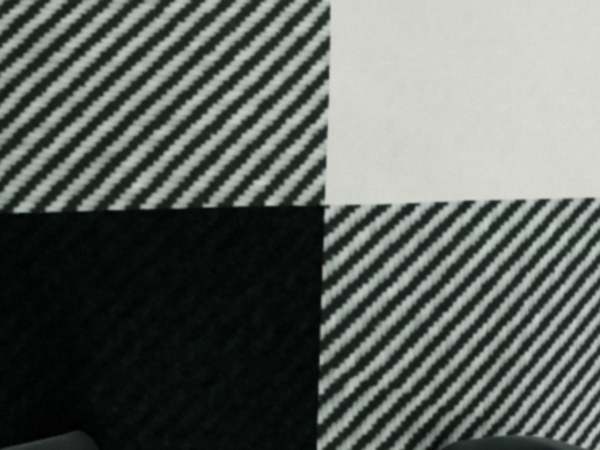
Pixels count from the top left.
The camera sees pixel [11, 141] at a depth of 9.5 cm.
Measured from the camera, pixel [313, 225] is 9.8 cm away.
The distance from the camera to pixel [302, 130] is 10.0 cm.
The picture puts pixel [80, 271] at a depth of 9.4 cm.
